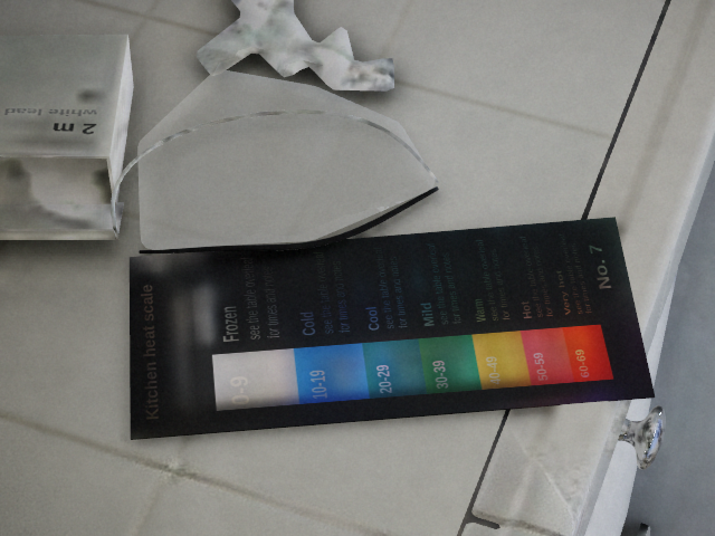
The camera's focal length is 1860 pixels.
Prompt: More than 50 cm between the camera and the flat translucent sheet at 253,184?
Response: Yes

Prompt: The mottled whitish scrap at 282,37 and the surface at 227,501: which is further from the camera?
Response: The mottled whitish scrap at 282,37

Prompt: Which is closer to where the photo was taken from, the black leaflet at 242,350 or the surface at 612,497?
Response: The black leaflet at 242,350

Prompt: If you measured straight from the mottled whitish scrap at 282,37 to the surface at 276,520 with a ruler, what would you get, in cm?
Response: 25.3 cm

